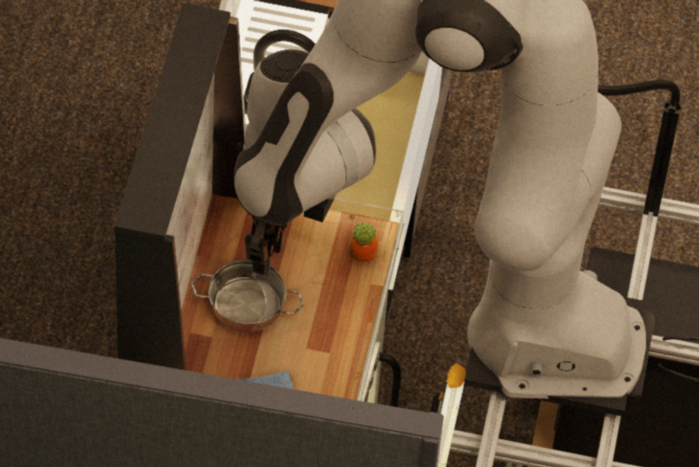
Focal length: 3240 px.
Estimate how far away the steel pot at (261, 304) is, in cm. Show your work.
True size ≈ 9.8 cm
Edge pixels: (220, 321), (273, 268)
Size in the image = sqrt((273 - 220)^2 + (321 - 268)^2) = 75 px
Distance = focal length * true size / size in the image = 3240 * 9.8 / 75 = 423.4 cm
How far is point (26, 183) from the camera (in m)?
4.854
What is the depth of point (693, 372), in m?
4.213
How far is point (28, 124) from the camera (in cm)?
491.9
